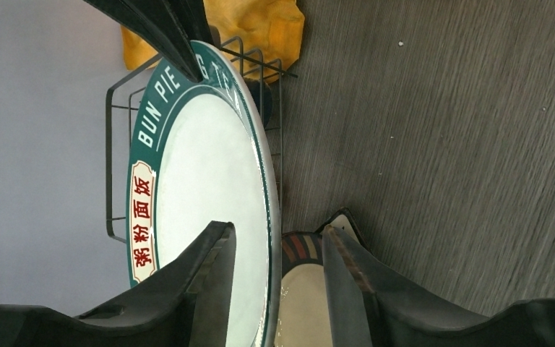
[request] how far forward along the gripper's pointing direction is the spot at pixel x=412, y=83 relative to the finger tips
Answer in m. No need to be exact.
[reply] 0.22 meters
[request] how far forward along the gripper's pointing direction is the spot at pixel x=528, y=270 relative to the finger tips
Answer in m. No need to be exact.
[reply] 0.06 meters
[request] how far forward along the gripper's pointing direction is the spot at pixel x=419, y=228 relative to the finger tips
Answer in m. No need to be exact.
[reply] 0.12 meters
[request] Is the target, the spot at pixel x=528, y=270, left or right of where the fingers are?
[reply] right
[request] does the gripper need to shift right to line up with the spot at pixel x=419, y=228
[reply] yes
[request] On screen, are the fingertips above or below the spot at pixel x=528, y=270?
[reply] above
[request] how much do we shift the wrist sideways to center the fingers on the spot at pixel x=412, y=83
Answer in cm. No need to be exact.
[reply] right 11 centimeters
